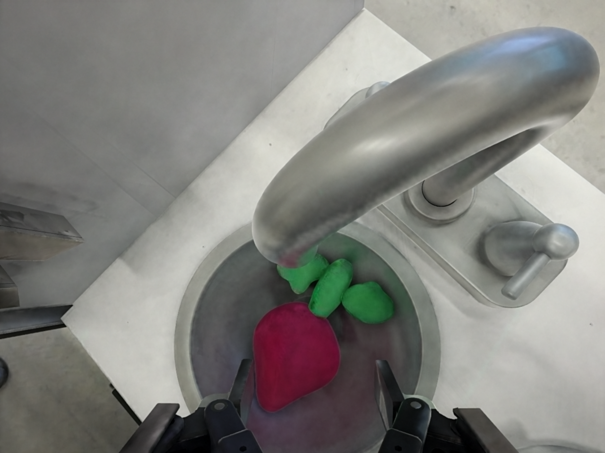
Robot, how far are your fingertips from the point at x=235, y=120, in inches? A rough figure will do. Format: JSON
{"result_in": 6}
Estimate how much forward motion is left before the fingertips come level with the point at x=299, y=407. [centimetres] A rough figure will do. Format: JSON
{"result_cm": 5}
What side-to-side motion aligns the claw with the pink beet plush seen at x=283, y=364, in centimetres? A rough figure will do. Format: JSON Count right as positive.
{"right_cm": -2}
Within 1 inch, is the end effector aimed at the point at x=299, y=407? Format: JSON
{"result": false}
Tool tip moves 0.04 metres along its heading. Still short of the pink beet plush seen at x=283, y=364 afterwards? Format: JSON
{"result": false}
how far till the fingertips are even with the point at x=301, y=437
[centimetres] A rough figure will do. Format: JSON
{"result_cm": 3}
